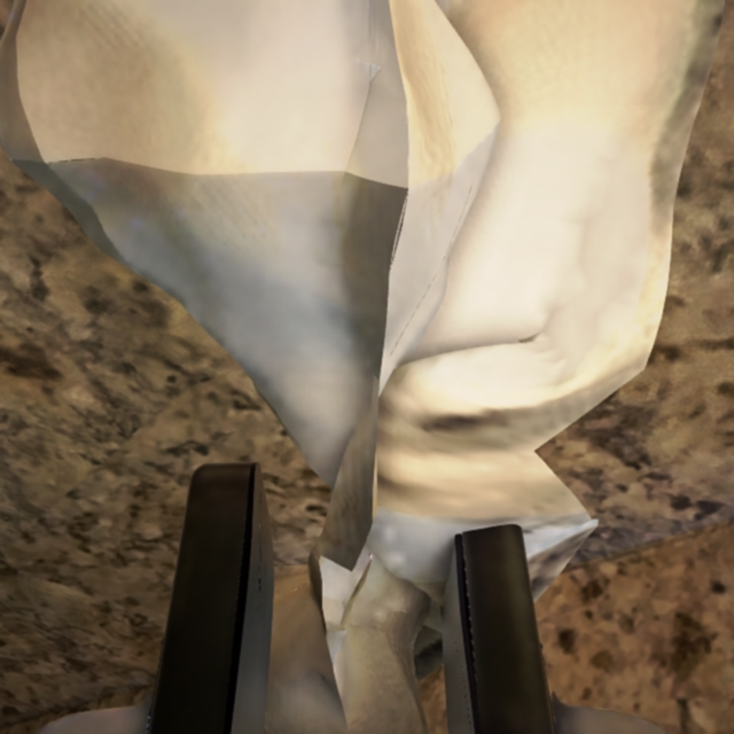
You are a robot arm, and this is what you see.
The range from the camera to the spot at pixel (173,523) is 287 millimetres.
Measured from the camera, the spot at pixel (14,25) is 71 millimetres away.
Ranking the spot at pixel (118,481) and the spot at pixel (280,712) by depth, the farther comes out as the spot at pixel (118,481).
The direct distance between the spot at pixel (435,26) and the spot at pixel (173,523) works out to 246 millimetres.
From the spot at pixel (535,494) to the spot at pixel (268,708) it is 43 millimetres.
